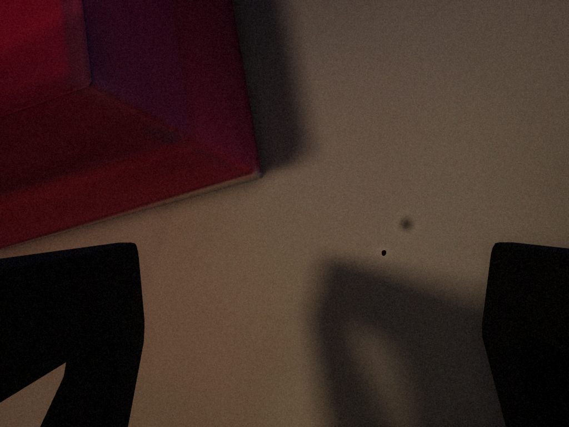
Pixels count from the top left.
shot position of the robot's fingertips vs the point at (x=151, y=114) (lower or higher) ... lower
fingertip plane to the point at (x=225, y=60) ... 3in
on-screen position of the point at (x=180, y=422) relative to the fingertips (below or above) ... below
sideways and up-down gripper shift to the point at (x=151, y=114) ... left 1in and up 1in
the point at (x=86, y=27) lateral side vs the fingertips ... left
